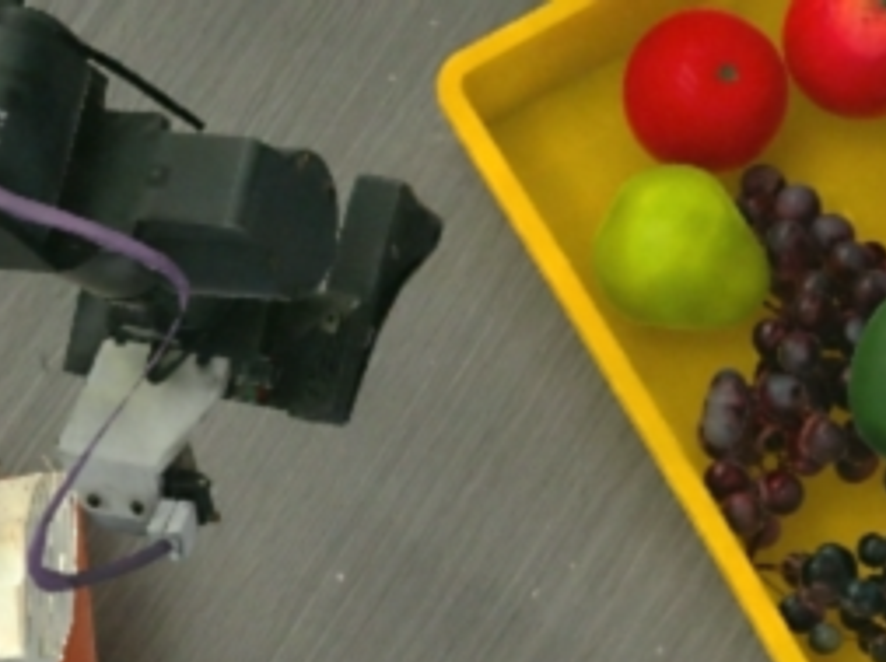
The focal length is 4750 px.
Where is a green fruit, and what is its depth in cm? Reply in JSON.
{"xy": [709, 257], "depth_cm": 219.5}
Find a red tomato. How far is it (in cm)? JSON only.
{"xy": [733, 75], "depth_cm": 220.5}
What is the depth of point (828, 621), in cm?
220.9
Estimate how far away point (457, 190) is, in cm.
227.6
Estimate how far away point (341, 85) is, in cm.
229.3
